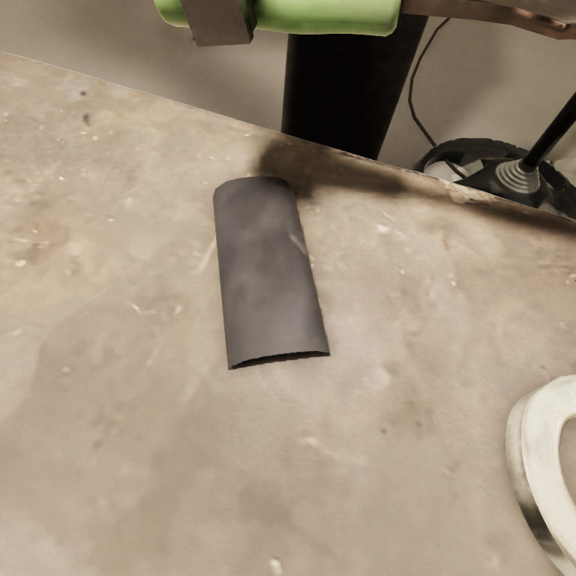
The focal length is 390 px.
Quick sanity check: the dark grey curved sheet at [277, 316] more than 100 mm out from the camera?
Answer: Yes
distance from point [219, 70] to the dark grey curved sheet at [277, 316]?
Answer: 1239 mm
What distance separates point [215, 430] from point [482, 35]?
Answer: 1786 mm
Estimate the extra distance from the camera to point [219, 70] compared with point [432, 477].
Answer: 1023 mm
Guess how far point [325, 48] is from the lens.
Answer: 475 mm
Along the viewing direction, how far away is point [246, 448]?
Answer: 175 mm
